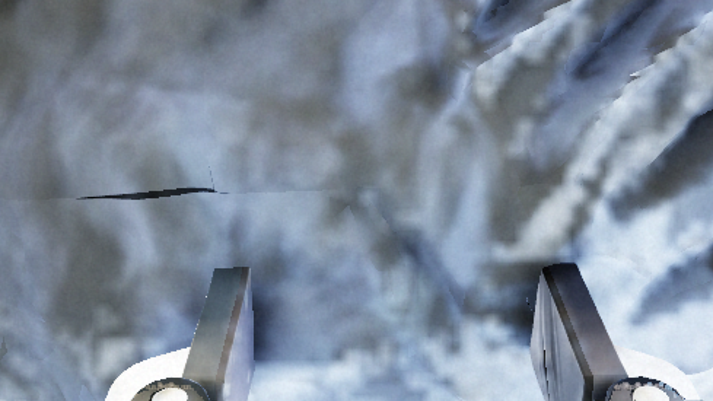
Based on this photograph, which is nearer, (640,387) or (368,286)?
(640,387)

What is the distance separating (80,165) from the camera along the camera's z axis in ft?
0.518

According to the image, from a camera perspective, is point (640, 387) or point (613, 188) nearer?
point (640, 387)

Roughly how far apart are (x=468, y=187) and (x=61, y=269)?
7.9 centimetres

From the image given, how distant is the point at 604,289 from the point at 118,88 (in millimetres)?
105

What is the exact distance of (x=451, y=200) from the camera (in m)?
0.155

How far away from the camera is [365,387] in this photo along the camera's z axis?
170 millimetres

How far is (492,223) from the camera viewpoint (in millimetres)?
154

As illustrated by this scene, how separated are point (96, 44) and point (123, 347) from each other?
6.1 centimetres

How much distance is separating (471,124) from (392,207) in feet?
0.069

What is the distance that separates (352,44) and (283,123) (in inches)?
0.77

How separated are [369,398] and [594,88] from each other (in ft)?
0.248

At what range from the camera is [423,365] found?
162mm

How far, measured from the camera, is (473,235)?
0.155 m

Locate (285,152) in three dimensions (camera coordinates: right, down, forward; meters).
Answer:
(-0.013, -0.009, 0.156)

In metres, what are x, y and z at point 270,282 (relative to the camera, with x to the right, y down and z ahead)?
(-0.017, 0.016, 0.165)

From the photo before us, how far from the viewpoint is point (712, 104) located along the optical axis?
0.181m

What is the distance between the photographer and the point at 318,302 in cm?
16.3

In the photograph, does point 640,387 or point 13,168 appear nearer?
point 640,387

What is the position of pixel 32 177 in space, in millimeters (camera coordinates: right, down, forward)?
(-62, -4, 161)

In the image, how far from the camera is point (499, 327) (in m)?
0.166
